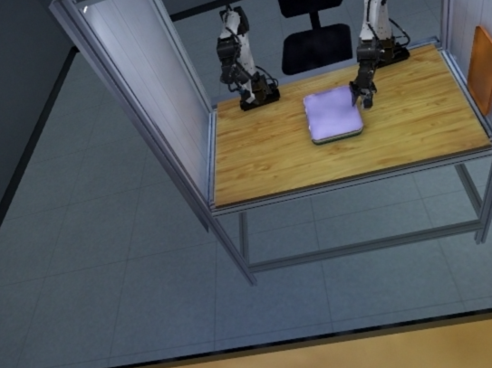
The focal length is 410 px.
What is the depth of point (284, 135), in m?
1.828
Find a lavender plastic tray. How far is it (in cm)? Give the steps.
Position in the image: (344, 118)
Endpoints: (307, 119), (356, 106)
Span in the image = √((356 - 307)² + (119 - 106)²) = 51 px
Physical span ≈ 21.6 cm
Depth = focal length · physical span / span in the image = 410 · 21.6 / 51 = 173.6 cm
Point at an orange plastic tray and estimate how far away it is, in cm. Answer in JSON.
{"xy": [483, 44], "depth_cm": 153.9}
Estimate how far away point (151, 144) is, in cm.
138.1
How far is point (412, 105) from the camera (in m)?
1.716
